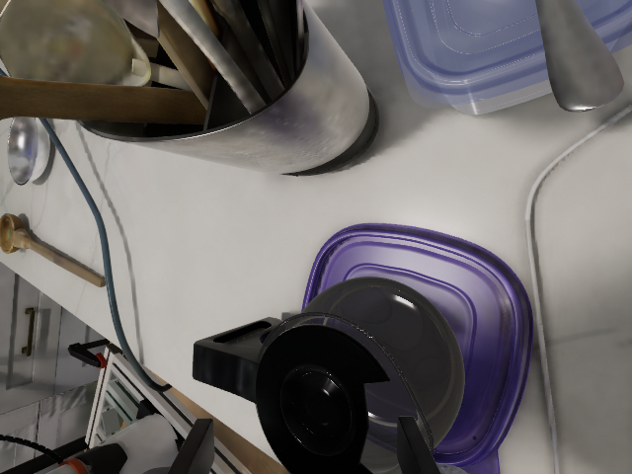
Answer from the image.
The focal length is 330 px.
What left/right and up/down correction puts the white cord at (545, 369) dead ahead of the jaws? That's 14.6 cm right and 0.7 cm up.
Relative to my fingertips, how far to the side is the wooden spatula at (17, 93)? Something like 14.2 cm left.
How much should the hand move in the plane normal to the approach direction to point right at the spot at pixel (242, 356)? To line the gripper up with the spot at pixel (242, 356) in its own frame, it should move 4.2 cm left and 1.2 cm up.
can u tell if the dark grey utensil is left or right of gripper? I'm going with left.
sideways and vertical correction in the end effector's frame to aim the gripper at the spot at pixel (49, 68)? Move the gripper 16.3 cm left and 19.4 cm up.
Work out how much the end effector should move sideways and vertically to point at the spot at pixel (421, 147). Shift 8.4 cm right and 15.1 cm up.
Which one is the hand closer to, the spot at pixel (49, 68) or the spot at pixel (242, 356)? The nearer one: the spot at pixel (242, 356).
